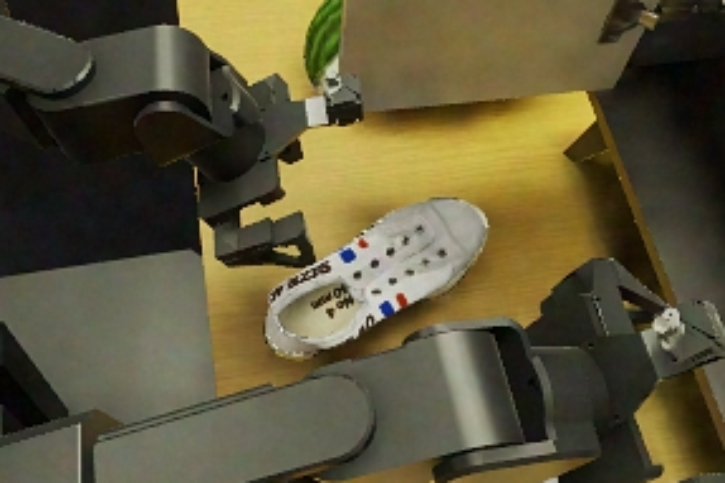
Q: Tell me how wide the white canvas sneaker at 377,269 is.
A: Approx. 8 centimeters.
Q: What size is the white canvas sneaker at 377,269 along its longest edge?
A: Approx. 24 centimeters.
